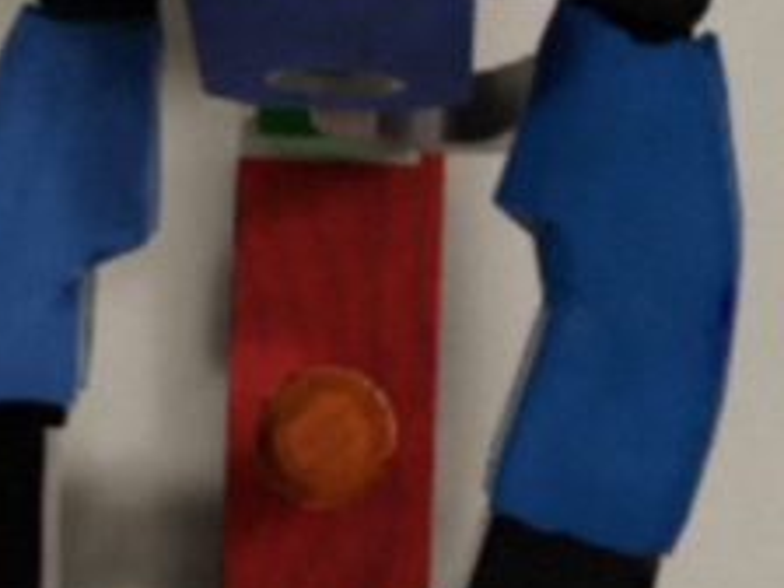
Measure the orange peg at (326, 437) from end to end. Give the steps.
Real size: about 1.5 cm
Opposite edges: (252, 437), (395, 437)
Apparent size = 395 - 252 = 143 px
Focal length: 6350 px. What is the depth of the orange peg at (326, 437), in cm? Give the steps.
Depth = focal length * real size / apparent size = 6350 * 1.5 / 143 = 66.6 cm
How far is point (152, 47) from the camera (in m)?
0.528
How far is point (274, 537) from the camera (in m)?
0.734
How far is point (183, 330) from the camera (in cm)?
75.0
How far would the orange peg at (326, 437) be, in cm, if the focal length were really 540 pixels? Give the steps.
Depth = focal length * real size / apparent size = 540 * 1.5 / 143 = 5.7 cm
